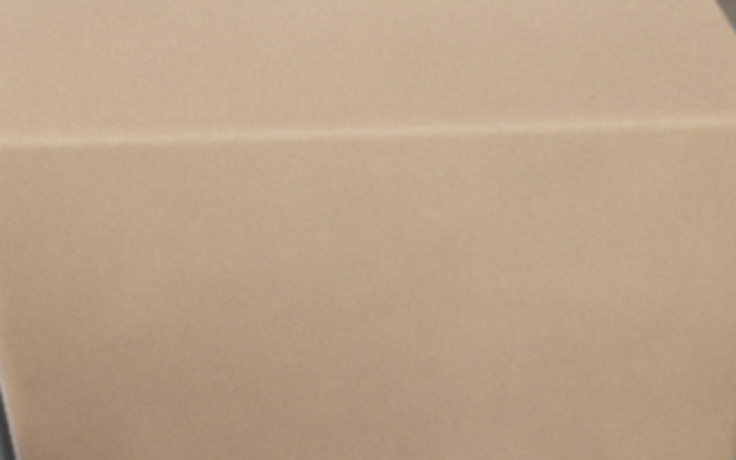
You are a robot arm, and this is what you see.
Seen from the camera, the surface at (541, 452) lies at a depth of 120 millimetres.
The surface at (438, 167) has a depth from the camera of 104 millimetres.
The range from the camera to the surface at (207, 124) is 104 millimetres.
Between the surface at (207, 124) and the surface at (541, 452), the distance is 38 millimetres.
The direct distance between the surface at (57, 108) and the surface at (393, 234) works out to 25 millimetres.
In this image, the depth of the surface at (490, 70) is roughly 109 millimetres.
